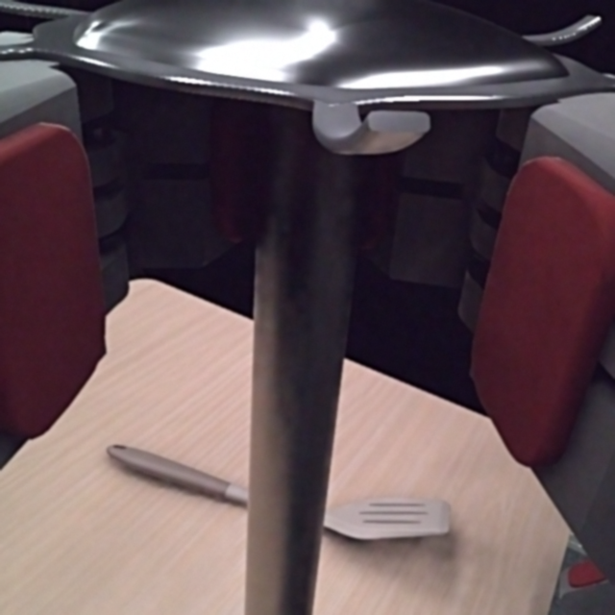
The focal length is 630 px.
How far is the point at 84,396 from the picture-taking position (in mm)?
641

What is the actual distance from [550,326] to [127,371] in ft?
2.175

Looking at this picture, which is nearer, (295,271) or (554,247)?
(554,247)

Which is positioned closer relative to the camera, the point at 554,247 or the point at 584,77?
the point at 554,247

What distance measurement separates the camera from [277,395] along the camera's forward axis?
0.118 metres

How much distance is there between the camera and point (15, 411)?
0.202ft

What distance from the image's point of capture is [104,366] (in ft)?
2.252

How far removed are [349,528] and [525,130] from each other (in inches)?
17.96

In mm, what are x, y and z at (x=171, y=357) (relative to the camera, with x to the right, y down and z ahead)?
(-154, 57, 712)

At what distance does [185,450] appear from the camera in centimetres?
59.0

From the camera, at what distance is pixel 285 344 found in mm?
111

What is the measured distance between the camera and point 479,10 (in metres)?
1.316

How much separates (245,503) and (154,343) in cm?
26.5

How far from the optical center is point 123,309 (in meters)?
0.789

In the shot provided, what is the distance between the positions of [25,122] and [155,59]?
0.019 m

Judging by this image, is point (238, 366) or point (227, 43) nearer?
point (227, 43)

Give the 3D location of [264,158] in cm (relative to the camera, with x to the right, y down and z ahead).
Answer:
(-0.7, -2.3, 9.8)
